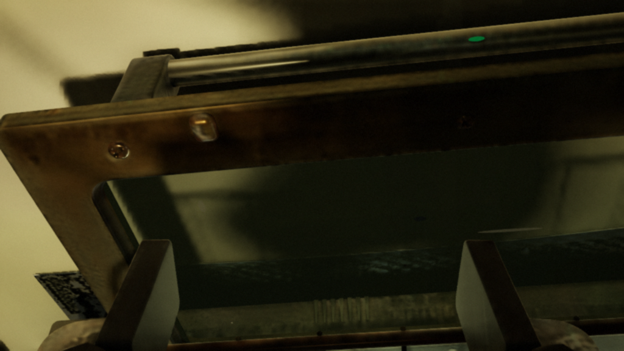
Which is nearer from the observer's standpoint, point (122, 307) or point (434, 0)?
point (122, 307)

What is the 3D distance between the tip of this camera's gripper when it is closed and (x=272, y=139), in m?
0.075

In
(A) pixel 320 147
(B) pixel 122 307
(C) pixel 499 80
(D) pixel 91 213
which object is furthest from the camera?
(D) pixel 91 213

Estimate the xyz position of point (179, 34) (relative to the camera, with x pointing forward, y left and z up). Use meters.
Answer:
(0.265, 0.059, 0.062)

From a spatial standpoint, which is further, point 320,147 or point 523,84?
point 320,147

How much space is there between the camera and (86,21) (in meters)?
0.261

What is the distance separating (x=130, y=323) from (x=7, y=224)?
0.281 metres

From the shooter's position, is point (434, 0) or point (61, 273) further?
point (61, 273)

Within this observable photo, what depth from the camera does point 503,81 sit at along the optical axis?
20.5 cm

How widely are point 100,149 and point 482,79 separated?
0.143 metres

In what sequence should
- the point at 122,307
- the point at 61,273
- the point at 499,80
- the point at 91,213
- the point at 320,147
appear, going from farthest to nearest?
1. the point at 61,273
2. the point at 91,213
3. the point at 320,147
4. the point at 499,80
5. the point at 122,307

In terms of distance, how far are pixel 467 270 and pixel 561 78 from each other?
3.72 inches

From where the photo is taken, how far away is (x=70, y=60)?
27.5 centimetres

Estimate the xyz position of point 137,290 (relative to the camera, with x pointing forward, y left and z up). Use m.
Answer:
(0.129, 0.037, -0.025)

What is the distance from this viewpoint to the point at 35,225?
0.360 m

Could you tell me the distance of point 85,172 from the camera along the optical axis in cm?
23.7

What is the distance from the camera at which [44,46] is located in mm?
269

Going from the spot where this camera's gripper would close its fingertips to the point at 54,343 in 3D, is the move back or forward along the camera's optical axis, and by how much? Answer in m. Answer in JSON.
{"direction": "back", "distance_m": 0.040}

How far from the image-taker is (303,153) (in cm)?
22.8

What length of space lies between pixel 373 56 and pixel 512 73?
60 millimetres

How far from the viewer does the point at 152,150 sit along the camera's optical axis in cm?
22.9

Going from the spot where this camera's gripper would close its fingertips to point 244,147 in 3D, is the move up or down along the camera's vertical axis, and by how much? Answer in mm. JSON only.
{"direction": "up", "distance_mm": 31}

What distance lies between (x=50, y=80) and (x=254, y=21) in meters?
0.103

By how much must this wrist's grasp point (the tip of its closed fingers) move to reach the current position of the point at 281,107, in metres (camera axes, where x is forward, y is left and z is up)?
(0.055, 0.012, 0.044)

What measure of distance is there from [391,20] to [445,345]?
0.173 m

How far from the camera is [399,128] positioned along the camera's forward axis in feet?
0.720

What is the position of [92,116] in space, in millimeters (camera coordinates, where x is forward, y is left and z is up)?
(220, 80, 22)
